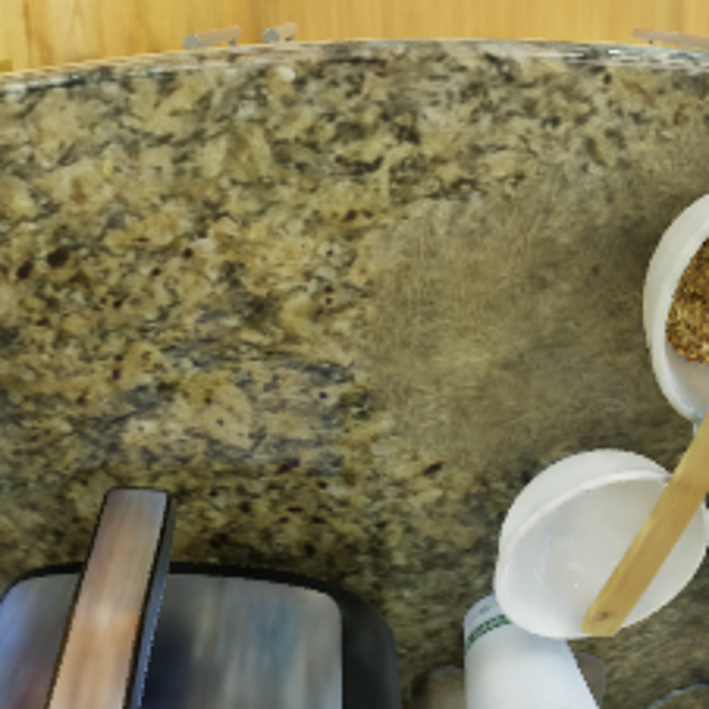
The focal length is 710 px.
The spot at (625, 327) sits 36.5 cm from the camera.
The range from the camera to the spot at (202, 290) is 34.8 cm.
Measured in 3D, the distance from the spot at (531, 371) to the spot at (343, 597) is 16.3 cm.
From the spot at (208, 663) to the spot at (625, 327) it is 27.6 cm.
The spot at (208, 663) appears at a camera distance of 31.4 cm.
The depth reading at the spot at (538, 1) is 104.3 cm.
